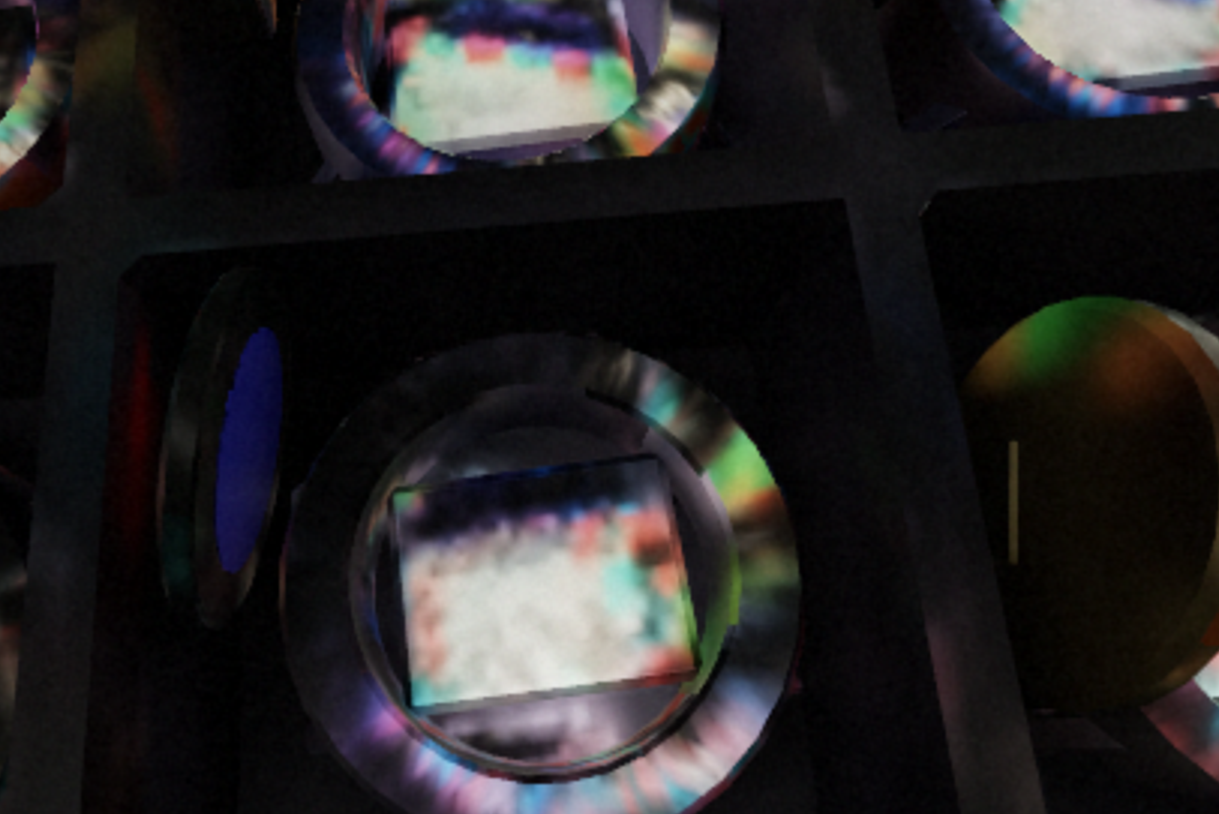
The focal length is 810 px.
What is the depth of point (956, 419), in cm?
6.4
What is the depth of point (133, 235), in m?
0.07
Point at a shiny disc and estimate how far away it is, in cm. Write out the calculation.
Position in the image: (508, 536)
Opposite edges: (279, 604), (807, 587)
Size in the image = √((807 - 279)² + (604 - 587)²) = 528 px
True size ≈ 4.7 cm
Depth = focal length × true size / size in the image = 810 × 4.7 / 528 = 7.2 cm
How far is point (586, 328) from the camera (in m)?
0.09
